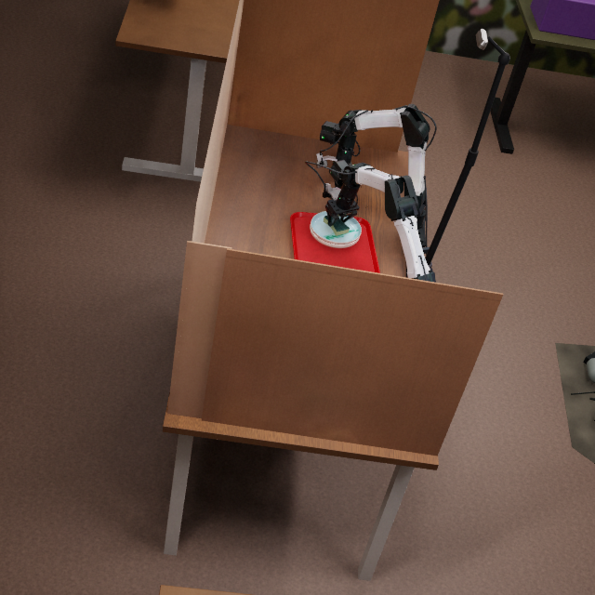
The camera is separated from the surface at (325, 247) by 11.2 ft.
Along the depth axis, the surface at (261, 94) lies beyond the surface at (64, 501) by 1.7 ft.
Along the camera's viewing axis, the surface at (399, 274) is 11.1 ft out.
